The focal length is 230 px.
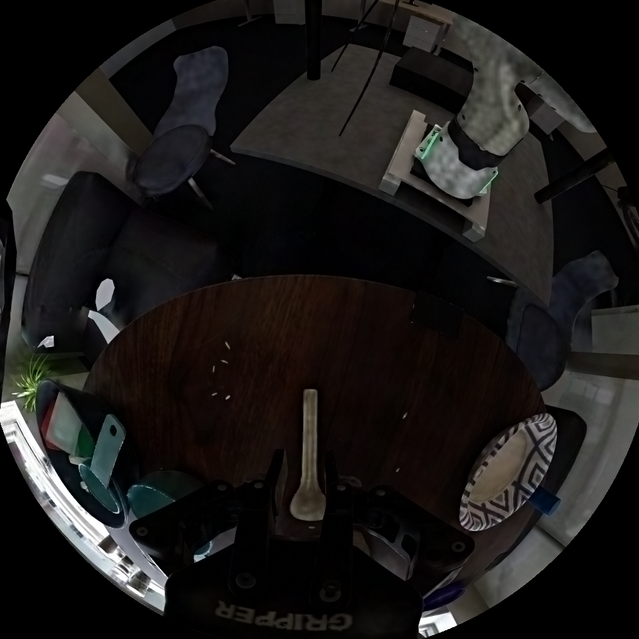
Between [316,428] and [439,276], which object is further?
[439,276]

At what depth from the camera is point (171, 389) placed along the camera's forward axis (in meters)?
0.173

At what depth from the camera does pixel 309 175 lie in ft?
4.248

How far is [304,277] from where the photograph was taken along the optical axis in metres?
0.178

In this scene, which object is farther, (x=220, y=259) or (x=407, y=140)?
(x=220, y=259)

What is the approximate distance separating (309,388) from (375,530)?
0.114 m

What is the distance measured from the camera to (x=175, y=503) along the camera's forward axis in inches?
2.54

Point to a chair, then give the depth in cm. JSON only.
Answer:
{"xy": [195, 93], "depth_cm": 77.6}

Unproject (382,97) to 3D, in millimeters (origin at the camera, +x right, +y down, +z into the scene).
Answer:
(193, -685, 458)

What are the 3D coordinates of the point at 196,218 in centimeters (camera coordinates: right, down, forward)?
(-81.1, -66.7, 127.2)

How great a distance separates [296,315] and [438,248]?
1284 millimetres

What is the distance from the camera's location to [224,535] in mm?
166

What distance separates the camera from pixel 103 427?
0.343 ft

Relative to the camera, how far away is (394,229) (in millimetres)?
1286

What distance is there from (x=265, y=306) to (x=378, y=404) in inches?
4.71

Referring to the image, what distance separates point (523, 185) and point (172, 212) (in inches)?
75.29

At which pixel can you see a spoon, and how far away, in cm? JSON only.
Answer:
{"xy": [312, 508], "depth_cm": 16.8}

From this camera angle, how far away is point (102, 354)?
173 millimetres

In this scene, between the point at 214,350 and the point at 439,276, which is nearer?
the point at 214,350
